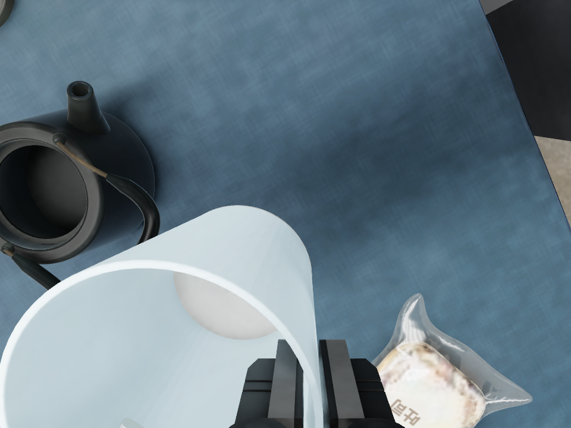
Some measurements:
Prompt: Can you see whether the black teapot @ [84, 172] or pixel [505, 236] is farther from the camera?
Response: Pixel [505, 236].

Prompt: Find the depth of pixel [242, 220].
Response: Approx. 0.170 m.

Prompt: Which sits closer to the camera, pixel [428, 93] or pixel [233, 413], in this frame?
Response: Pixel [233, 413].

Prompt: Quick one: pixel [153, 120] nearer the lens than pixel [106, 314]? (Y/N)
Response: N.

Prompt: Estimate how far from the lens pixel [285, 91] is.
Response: Approx. 0.308 m.

